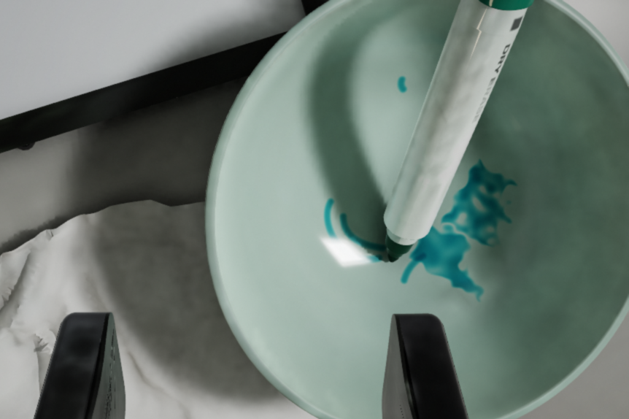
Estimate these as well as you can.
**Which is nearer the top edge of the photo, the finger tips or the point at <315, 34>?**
the point at <315, 34>

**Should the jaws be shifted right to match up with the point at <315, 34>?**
yes

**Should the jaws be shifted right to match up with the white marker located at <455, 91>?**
yes

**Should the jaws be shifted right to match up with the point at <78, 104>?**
no

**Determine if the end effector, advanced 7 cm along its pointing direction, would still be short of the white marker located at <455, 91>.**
yes

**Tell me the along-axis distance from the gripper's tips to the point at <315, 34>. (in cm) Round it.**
16 cm

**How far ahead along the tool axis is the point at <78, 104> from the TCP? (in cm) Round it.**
16 cm

